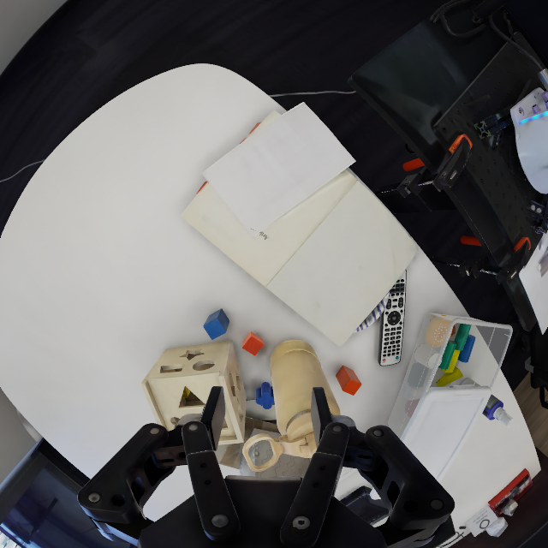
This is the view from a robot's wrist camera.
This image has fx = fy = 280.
Prompt: The white paper located at column 272, row 151 and point column 500, row 448: which is further from the camera?
A) point column 500, row 448
B) the white paper located at column 272, row 151
Response: A

Prompt: Point column 536, row 154 and the striped plate located at column 370, row 318: which is further from the camera?
A) point column 536, row 154
B) the striped plate located at column 370, row 318
Response: B

Prompt: Would point column 474, row 238 be more than 100 centimetres from the camera in this shot?
A) Yes
B) No
Response: B

